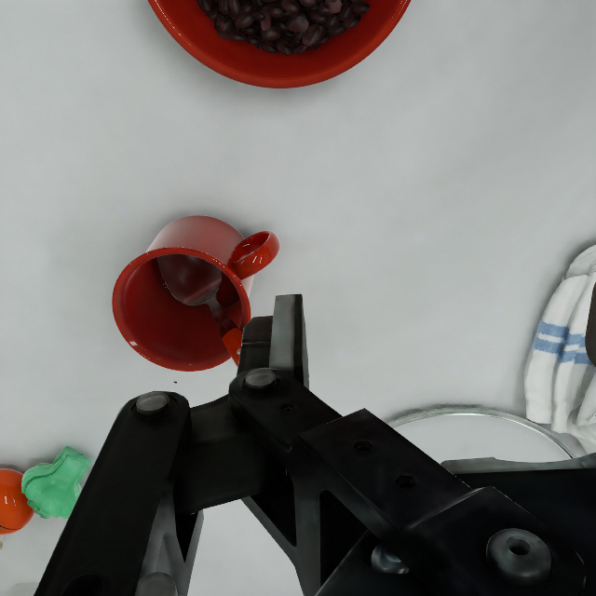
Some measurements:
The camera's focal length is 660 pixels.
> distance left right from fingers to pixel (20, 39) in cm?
21.8 centimeters to the left
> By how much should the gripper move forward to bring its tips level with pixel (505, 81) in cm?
30.5 centimeters
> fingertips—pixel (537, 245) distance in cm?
35.0 centimeters
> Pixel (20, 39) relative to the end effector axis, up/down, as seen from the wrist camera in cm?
4.5 centimeters up
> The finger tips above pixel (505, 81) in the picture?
no
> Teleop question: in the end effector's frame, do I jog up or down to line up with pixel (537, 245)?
down
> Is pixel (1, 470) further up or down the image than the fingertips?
down
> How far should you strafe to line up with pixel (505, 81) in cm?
10.4 centimeters to the right
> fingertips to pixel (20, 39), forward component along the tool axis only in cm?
32.5 centimeters
